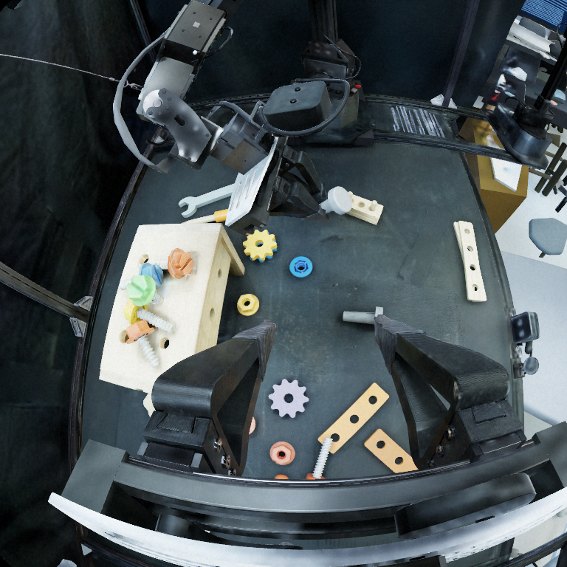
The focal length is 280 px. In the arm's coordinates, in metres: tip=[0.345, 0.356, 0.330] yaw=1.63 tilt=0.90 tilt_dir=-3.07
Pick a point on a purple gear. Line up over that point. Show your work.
Purple gear: at (298, 402)
Where the gripper would land: (321, 368)
Gap right in the image ≈ -0.030 m
Gap up in the image ≈ -0.047 m
Image right, in the arm's axes = (cos(yaw), sin(yaw)) = (cos(1.63), sin(1.63)) = (-0.059, 0.998)
Image up, in the arm's axes = (-sin(yaw), cos(yaw)) = (-0.998, -0.059)
Move = gap right × image right + gap up × image up = -0.030 × (-0.059, 0.998) + (-0.047) × (-0.998, -0.059) = (0.049, -0.027) m
Goal = tip + move = (0.345, 0.356) + (0.049, -0.027) = (0.394, 0.329) m
Distance to move = √(0.049² + (-0.027)²) = 0.056 m
Already lined up (within 0.02 m)? 0.056 ≥ 0.02, so no
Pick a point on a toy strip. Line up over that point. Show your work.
Toy strip: at (358, 407)
Where the gripper would land: (321, 368)
Gap right in the image ≈ 0.050 m
Gap up in the image ≈ -0.054 m
Image right, in the arm's axes = (cos(yaw), sin(yaw)) = (cos(1.63), sin(1.63)) = (-0.059, 0.998)
Image up, in the arm's axes = (-sin(yaw), cos(yaw)) = (-0.998, -0.059)
Move = gap right × image right + gap up × image up = 0.050 × (-0.059, 0.998) + (-0.054) × (-0.998, -0.059) = (0.051, 0.053) m
Goal = tip + move = (0.345, 0.356) + (0.051, 0.053) = (0.396, 0.409) m
Distance to move = √(0.051² + 0.053²) = 0.074 m
Already lined up (within 0.02 m)? 0.074 ≥ 0.02, so no
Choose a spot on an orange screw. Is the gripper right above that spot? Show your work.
Orange screw: at (183, 266)
Where the gripper would land: (321, 368)
Gap right in the image ≈ -0.145 m
Gap up in the image ≈ 0.088 m
Image right, in the arm's axes = (cos(yaw), sin(yaw)) = (cos(1.63), sin(1.63)) = (-0.059, 0.998)
Image up, in the arm's axes = (-sin(yaw), cos(yaw)) = (-0.998, -0.059)
Move = gap right × image right + gap up × image up = -0.145 × (-0.059, 0.998) + 0.088 × (-0.998, -0.059) = (-0.079, -0.150) m
Goal = tip + move = (0.345, 0.356) + (-0.079, -0.150) = (0.266, 0.206) m
Distance to move = √((-0.079)² + (-0.150)²) = 0.170 m
Lined up (within 0.02 m)? 0.170 ≥ 0.02, so no
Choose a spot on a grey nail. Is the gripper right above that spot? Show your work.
Grey nail: at (339, 196)
Where the gripper would land: (321, 368)
Gap right in the image ≈ 0.022 m
Gap up in the image ≈ 0.174 m
Image right, in the arm's axes = (cos(yaw), sin(yaw)) = (cos(1.63), sin(1.63)) = (-0.059, 0.998)
Image up, in the arm's axes = (-sin(yaw), cos(yaw)) = (-0.998, -0.059)
Move = gap right × image right + gap up × image up = 0.022 × (-0.059, 0.998) + 0.174 × (-0.998, -0.059) = (-0.175, 0.012) m
Goal = tip + move = (0.345, 0.356) + (-0.175, 0.012) = (0.170, 0.368) m
Distance to move = √((-0.175)² + 0.012²) = 0.175 m
Lined up (within 0.02 m)? 0.175 ≥ 0.02, so no
